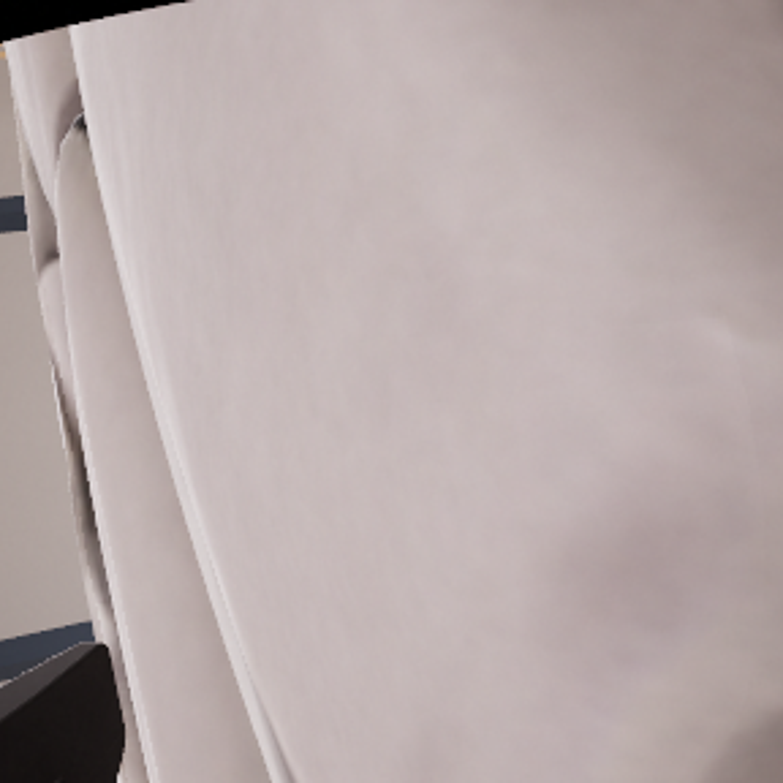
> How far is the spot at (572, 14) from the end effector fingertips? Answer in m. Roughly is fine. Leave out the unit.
0.08
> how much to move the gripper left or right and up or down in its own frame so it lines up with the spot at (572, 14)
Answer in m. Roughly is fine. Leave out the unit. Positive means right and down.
(0.01, -0.06)
